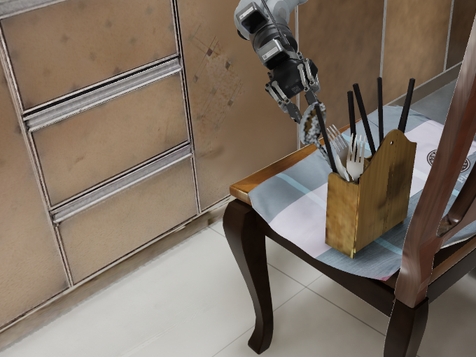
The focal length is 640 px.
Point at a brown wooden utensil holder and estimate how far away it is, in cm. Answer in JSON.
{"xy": [390, 171], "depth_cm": 99.5}
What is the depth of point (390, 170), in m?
1.00
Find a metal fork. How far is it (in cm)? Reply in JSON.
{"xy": [356, 169], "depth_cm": 93.9}
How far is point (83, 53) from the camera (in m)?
1.33
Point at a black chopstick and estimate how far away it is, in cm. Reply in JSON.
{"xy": [370, 138], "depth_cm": 104.4}
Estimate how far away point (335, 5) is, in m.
1.85
